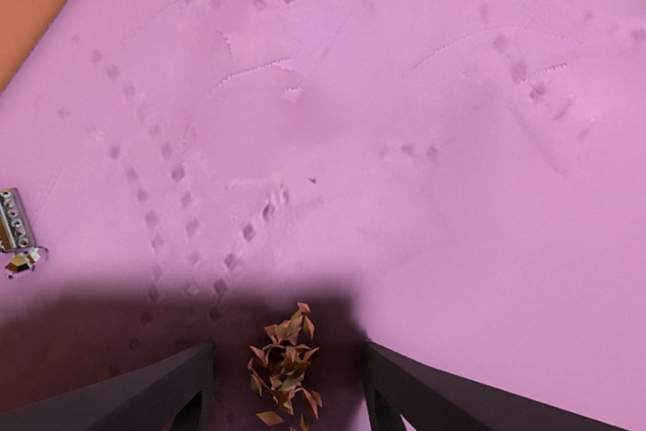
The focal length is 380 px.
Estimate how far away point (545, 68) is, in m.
0.106
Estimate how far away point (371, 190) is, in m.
0.110
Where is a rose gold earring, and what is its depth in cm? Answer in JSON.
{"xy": [286, 339], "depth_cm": 10.6}
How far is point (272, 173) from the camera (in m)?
0.110
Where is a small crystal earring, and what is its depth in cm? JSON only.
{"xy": [8, 229], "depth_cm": 10.7}
